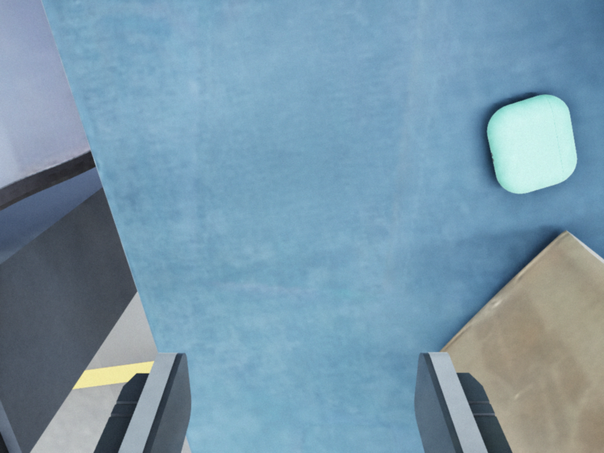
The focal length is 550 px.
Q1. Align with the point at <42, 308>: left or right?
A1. left

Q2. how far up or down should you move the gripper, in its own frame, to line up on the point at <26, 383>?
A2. down 7.7 in

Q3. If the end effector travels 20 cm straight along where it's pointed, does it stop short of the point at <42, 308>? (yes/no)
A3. yes

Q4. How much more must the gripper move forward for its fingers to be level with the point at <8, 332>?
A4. roughly 9.2 in

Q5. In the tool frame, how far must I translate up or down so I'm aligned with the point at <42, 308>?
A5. down 6.4 in

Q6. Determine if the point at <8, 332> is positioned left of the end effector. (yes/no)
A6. yes

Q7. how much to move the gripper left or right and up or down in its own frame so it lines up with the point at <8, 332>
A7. left 8.8 in and down 5.9 in

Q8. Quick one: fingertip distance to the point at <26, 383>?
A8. roughly 14.6 in

